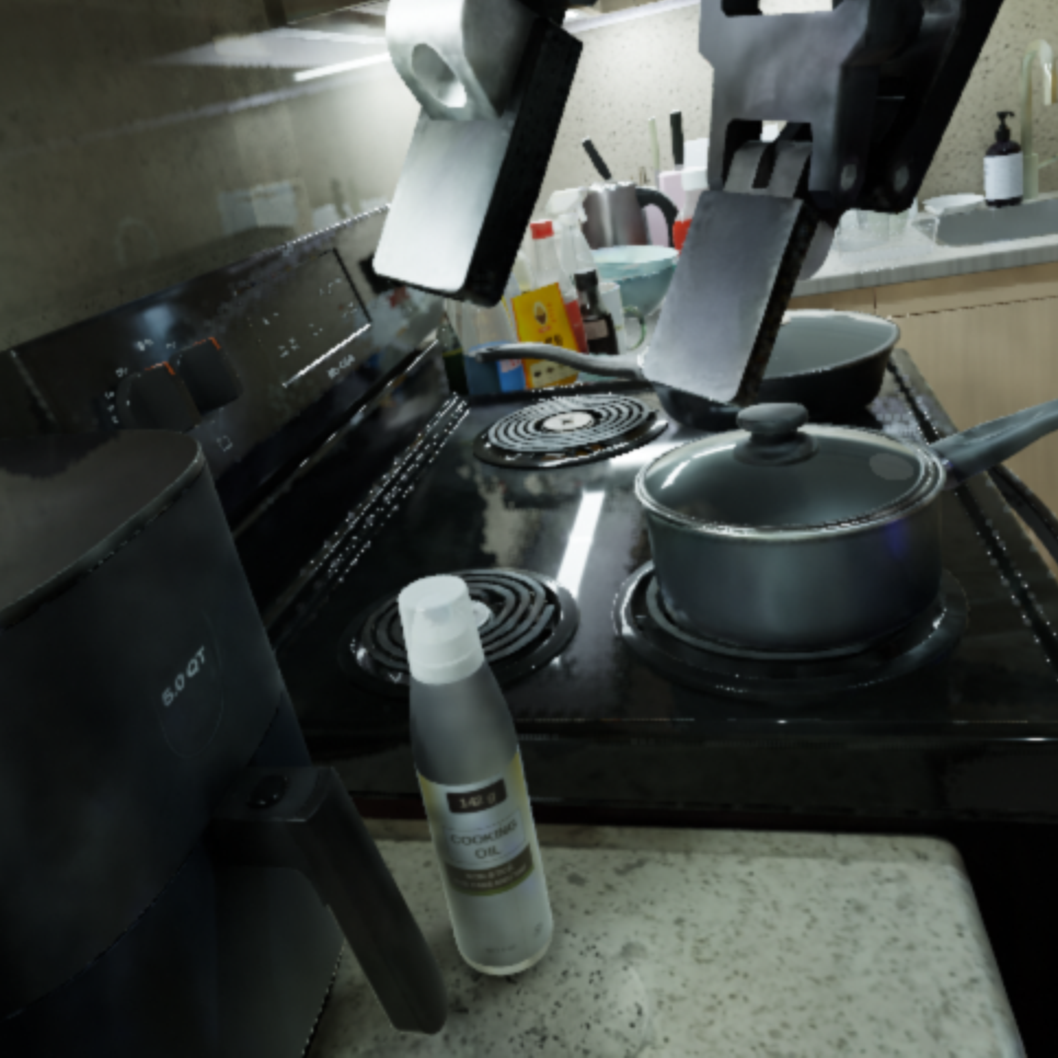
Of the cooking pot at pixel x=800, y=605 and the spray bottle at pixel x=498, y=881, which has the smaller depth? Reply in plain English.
The spray bottle is closer to the camera.
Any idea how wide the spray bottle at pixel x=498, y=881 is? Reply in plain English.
The spray bottle at pixel x=498, y=881: about 51 mm.
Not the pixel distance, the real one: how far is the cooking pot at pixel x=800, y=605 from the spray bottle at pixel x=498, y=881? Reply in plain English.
~247 mm
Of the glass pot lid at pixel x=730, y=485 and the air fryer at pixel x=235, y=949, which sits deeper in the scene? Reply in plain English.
The glass pot lid is further.
